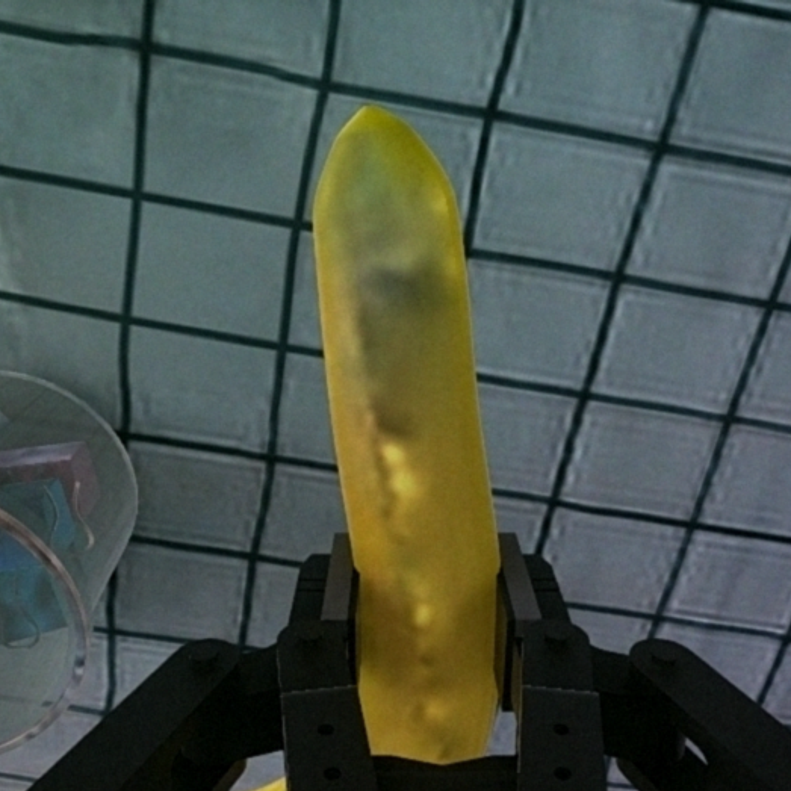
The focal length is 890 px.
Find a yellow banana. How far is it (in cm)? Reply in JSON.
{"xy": [433, 657], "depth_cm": 18.0}
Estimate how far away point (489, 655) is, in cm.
18.7
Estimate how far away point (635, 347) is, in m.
0.271
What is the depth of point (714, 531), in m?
0.297
